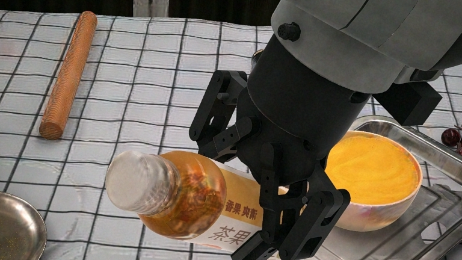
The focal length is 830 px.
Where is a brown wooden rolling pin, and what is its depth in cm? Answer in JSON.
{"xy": [83, 41], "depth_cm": 99.0}
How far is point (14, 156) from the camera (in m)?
0.850
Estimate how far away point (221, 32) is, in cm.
107.6
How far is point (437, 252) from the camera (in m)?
0.746
